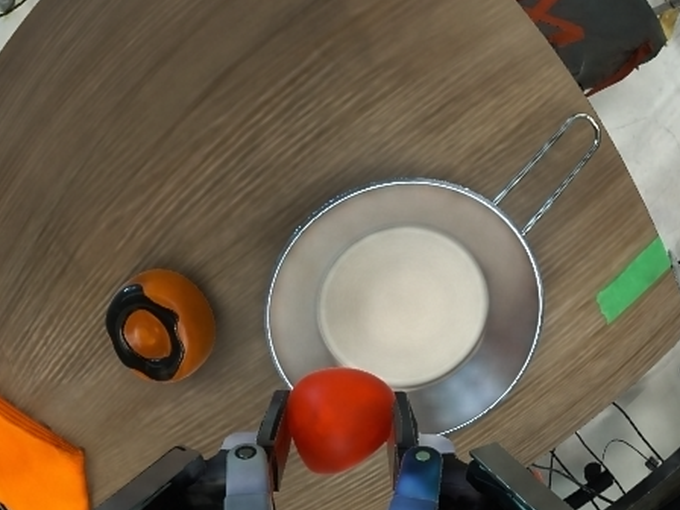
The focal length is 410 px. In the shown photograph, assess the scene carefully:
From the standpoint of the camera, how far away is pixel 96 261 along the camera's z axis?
0.211 metres

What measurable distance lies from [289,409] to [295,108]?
13.8 cm

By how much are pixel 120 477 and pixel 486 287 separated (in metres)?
0.289

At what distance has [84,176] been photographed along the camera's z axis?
202 millimetres

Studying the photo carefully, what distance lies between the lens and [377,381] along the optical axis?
0.143 metres

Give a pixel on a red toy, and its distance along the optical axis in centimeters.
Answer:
(352, 416), 12.9 centimeters

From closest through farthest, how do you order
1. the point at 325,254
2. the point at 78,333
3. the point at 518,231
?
1. the point at 518,231
2. the point at 325,254
3. the point at 78,333

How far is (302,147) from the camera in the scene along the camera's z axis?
7.67 inches

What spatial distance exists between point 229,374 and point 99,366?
9.3 cm

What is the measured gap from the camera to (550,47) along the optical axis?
0.584 feet

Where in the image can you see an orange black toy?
(144, 325)

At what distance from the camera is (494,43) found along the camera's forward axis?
0.180 metres

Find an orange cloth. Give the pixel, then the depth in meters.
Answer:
(29, 487), 0.235 meters

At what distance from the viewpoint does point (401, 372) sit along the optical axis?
0.214 meters

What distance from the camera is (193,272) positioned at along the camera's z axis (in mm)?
209

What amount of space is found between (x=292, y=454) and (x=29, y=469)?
235mm

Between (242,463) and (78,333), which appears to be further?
(78,333)

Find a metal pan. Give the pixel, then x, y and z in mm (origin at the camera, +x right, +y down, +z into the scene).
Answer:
[427, 251], at (44, -2, 201)

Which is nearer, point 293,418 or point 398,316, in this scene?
point 293,418

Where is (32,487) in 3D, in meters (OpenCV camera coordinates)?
(-0.265, 0.196, 0.236)

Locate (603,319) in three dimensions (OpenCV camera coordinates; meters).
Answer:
(0.158, 0.038, 0.206)
